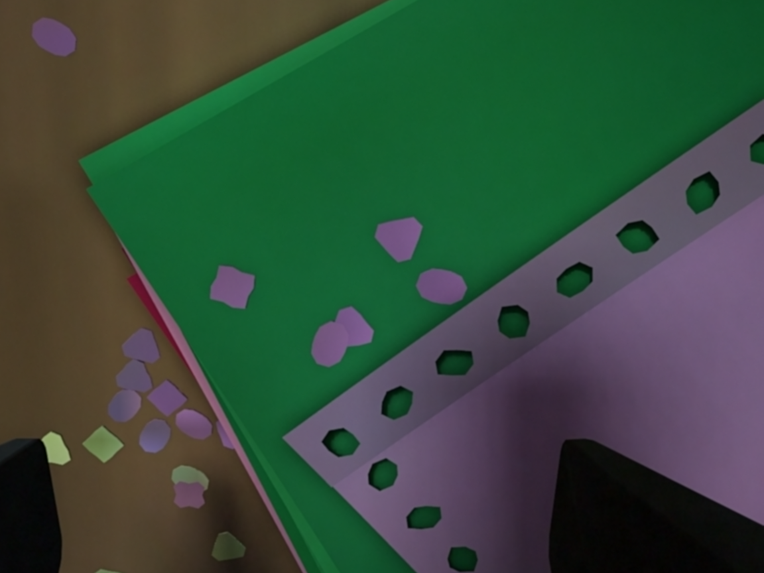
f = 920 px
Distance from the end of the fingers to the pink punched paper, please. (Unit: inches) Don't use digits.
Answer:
Two inches
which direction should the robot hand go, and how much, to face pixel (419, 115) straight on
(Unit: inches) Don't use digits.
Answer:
Right by one inch, up by one inch
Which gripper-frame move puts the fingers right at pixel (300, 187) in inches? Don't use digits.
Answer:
Left by zero inches, up by one inch, forward by two inches
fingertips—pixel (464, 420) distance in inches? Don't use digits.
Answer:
Two inches
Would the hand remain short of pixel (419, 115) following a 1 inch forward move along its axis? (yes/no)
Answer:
Yes
